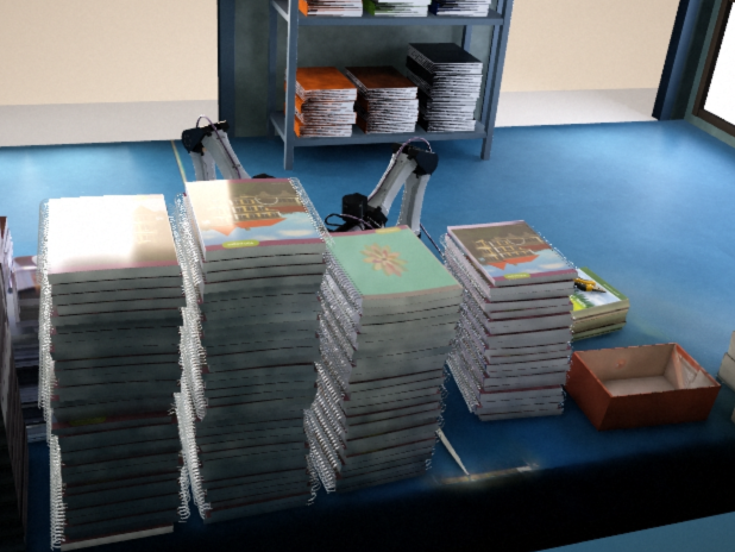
pixel (456, 308) distance from the shallow open box at (598, 382): 0.55 metres
pixel (272, 38) distance from the green spiral notebook at (368, 267): 1.93 metres
pixel (226, 143) distance from pixel (597, 288): 1.14 metres
pixel (350, 370) distance from pixel (704, 282): 1.57 metres
the shallow open box at (598, 382) depth: 2.09 metres
sensor-to-pixel (699, 415) distance: 2.16 metres
range to pixel (226, 143): 2.47 metres
pixel (704, 282) z distance from camera: 2.81 metres
